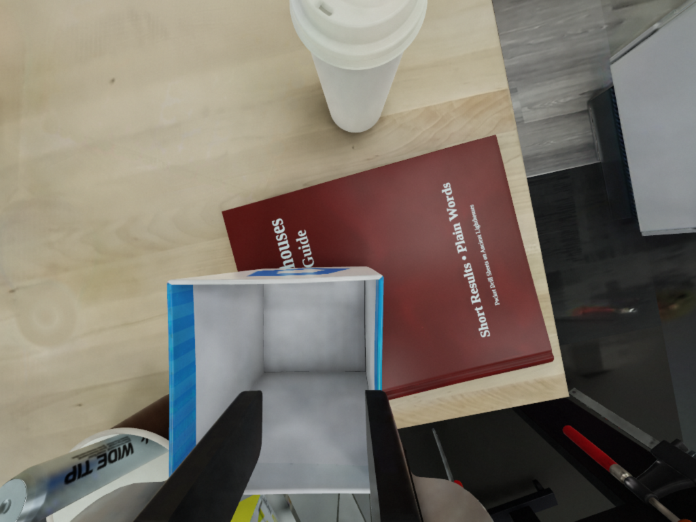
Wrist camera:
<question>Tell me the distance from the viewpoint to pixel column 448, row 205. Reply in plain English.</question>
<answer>Approximately 17.3 cm.</answer>
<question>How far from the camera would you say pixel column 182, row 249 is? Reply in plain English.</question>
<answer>It's 21.8 cm away.</answer>
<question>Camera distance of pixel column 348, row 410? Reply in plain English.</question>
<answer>I'd estimate 12.8 cm.</answer>
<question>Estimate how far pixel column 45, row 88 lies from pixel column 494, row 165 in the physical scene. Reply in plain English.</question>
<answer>approx 45.8 cm</answer>
